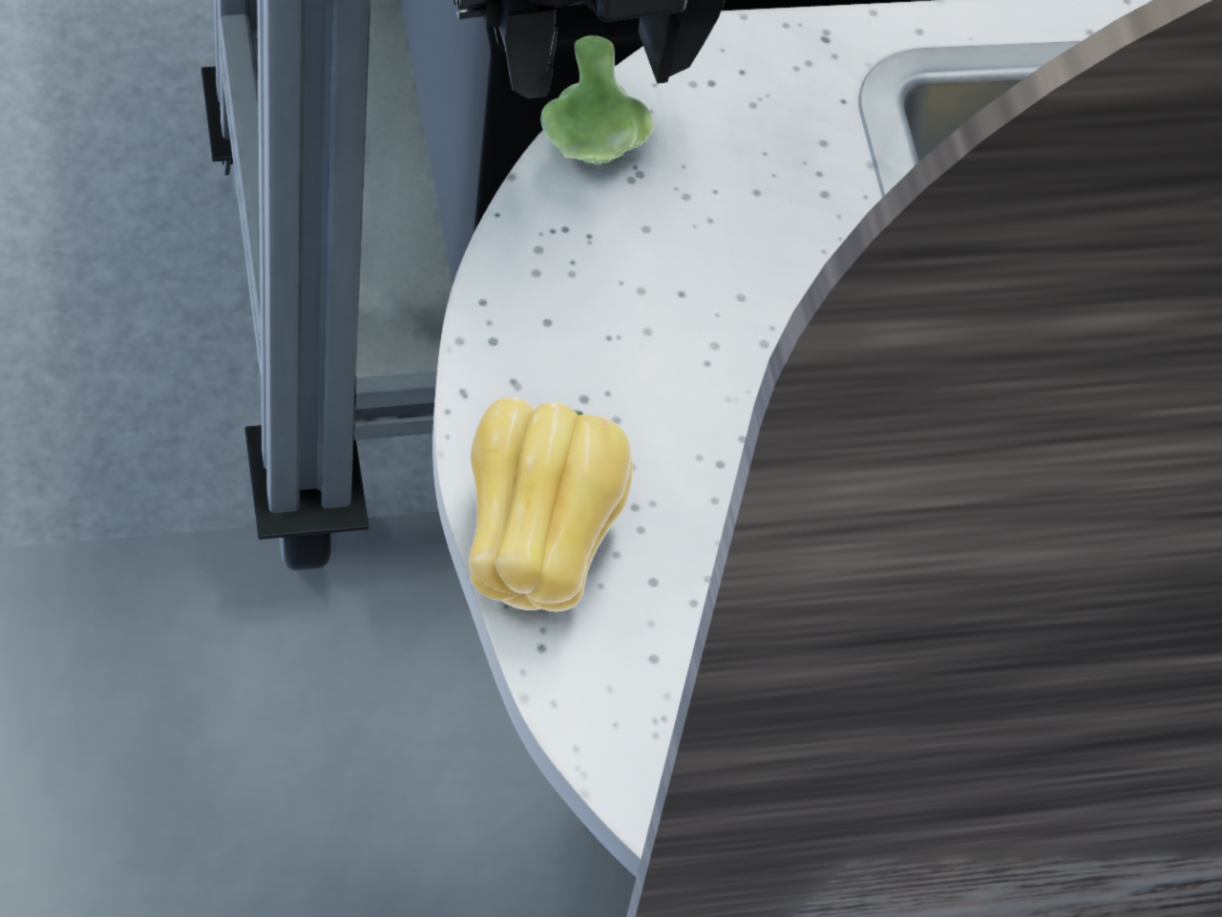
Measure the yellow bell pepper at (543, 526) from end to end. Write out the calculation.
Actual size ≈ 6.2 cm
Edge pixels: (534, 610), (558, 403)
Size in pixels = √((558 - 534)² + (610 - 403)²) = 208 px
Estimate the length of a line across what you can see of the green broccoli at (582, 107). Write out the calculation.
Actual size ≈ 3.0 cm
Edge pixels: (543, 129), (621, 86)
Size in pixels = √((621 - 543)² + (129 - 86)²) = 89 px
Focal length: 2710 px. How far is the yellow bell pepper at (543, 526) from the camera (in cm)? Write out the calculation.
Distance from the camera = focal length × actual size / size in pixels = 2710 × 6.2 / 208 = 80.8 cm
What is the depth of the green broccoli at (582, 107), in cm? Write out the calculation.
Distance from the camera = focal length × actual size / size in pixels = 2710 × 3.0 / 89 = 91.3 cm
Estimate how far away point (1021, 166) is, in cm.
42.0
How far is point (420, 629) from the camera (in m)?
1.456
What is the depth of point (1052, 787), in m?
0.612
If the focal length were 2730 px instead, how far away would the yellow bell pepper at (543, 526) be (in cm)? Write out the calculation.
Distance from the camera = focal length × actual size / size in pixels = 2730 × 6.2 / 208 = 81.4 cm
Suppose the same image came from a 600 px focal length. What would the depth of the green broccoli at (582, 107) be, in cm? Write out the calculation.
Distance from the camera = focal length × actual size / size in pixels = 600 × 3.0 / 89 = 20.2 cm
